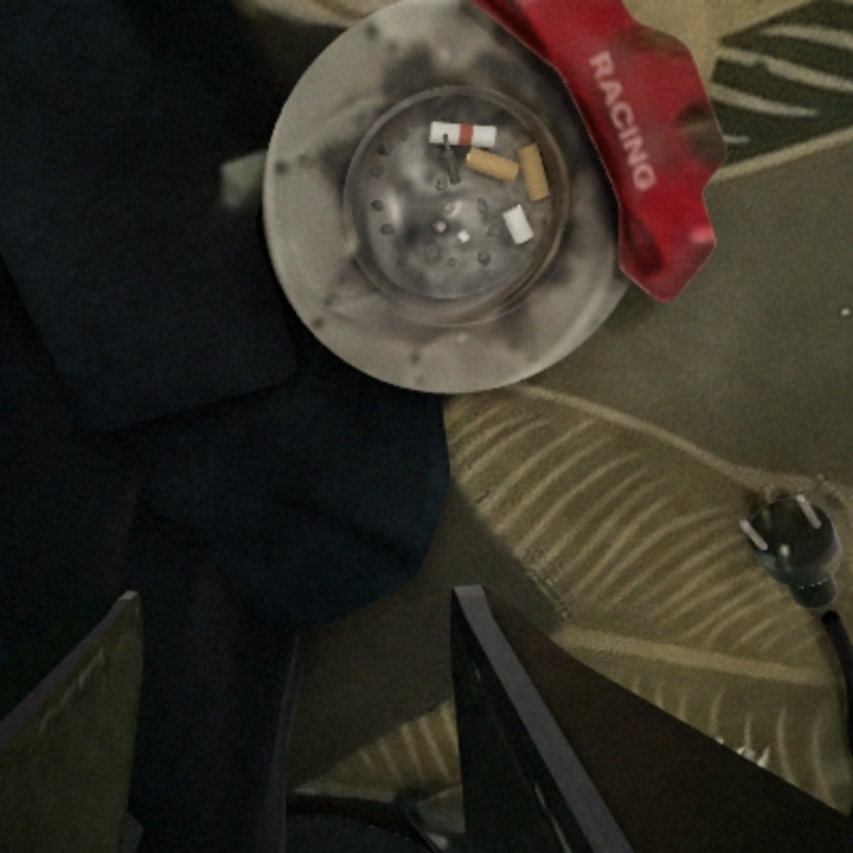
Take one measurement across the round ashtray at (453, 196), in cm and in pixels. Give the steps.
Physical size ~ 15.6 cm
Edges: (262, 196), (703, 196)
Apparent size = 703 - 262 = 441 px
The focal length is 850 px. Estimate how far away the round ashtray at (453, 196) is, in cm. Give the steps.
Distance = focal length * physical size / apparent size = 850 * 15.6 / 441 = 30.1 cm
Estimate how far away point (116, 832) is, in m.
0.103
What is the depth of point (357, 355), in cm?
32.9
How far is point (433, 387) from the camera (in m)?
0.331
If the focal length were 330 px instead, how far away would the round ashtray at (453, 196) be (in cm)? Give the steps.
Distance = focal length * physical size / apparent size = 330 * 15.6 / 441 = 11.7 cm
